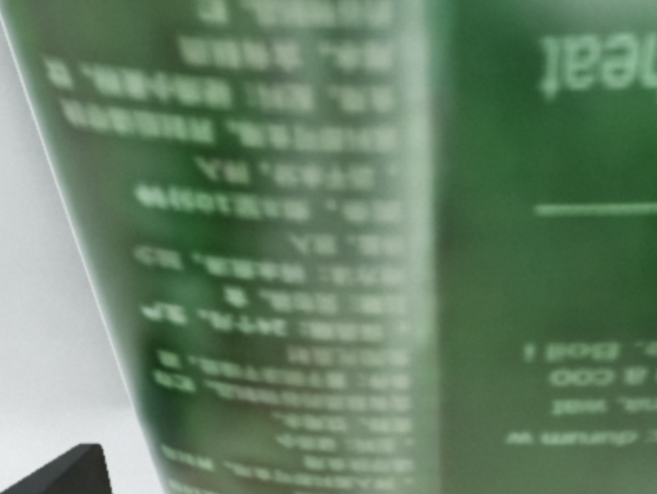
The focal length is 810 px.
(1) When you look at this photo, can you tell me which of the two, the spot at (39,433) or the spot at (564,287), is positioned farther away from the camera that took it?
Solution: spot at (39,433)
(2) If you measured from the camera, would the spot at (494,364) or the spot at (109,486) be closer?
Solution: spot at (494,364)
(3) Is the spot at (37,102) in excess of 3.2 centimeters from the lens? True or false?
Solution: True.
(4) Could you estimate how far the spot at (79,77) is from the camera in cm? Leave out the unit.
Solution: 7.4
